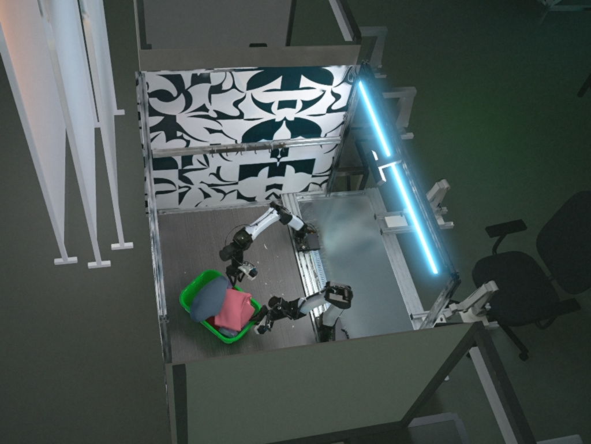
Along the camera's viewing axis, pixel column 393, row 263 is 3.41m out.
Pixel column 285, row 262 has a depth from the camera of 3.32m.
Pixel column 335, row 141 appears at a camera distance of 3.28m.
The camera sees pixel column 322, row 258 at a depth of 3.36m.
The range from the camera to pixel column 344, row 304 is 2.73m.
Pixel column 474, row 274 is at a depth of 3.81m.
